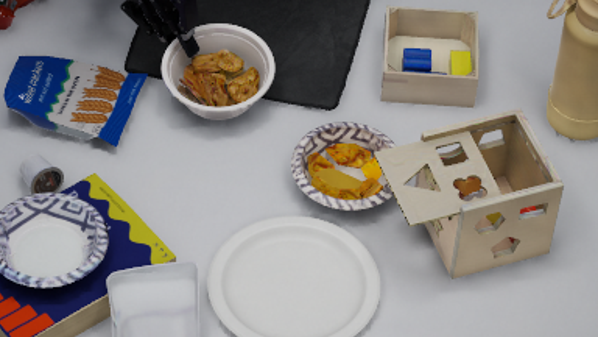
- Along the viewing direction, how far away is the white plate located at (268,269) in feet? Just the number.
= 8.6
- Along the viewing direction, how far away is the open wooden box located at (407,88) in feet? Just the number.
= 9.2
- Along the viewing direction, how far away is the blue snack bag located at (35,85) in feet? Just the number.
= 9.1
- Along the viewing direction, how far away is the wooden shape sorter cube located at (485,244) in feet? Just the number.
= 8.5
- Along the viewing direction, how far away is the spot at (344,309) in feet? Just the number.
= 8.5
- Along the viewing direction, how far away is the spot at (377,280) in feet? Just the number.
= 8.6
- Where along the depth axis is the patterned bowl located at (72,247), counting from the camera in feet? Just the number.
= 8.5
